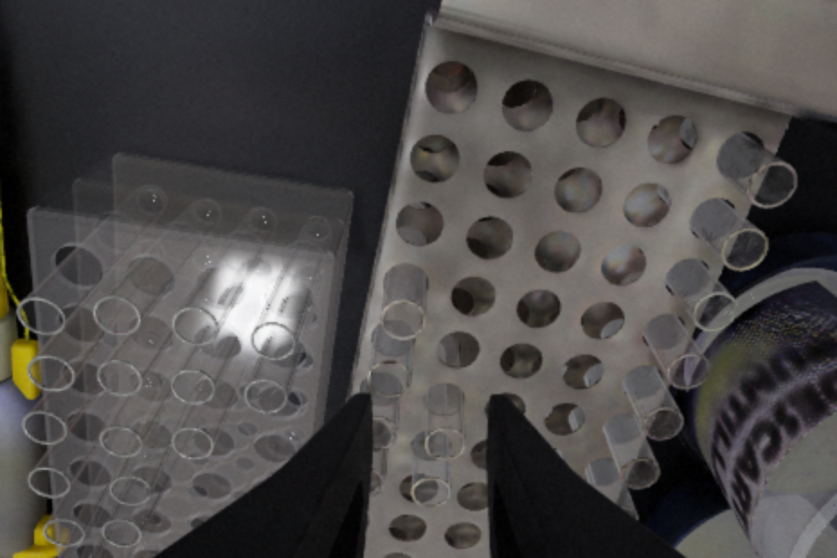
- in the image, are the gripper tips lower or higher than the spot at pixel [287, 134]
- lower
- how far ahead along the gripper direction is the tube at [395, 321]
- about 2.0 inches
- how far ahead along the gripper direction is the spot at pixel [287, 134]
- about 4.9 inches
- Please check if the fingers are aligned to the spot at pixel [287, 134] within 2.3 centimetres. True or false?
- false
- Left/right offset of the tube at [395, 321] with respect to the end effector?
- 0.4 inches to the left
